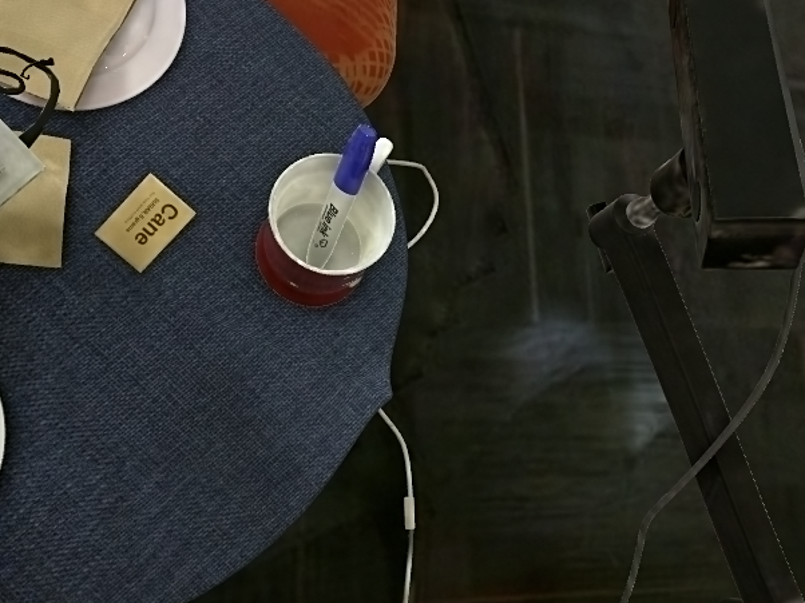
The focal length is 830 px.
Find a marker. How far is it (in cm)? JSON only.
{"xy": [324, 230], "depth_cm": 63.9}
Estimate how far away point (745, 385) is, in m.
1.614
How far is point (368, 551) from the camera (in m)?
1.368
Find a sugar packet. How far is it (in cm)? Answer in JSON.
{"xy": [135, 225], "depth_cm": 65.0}
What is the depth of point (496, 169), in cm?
156.2
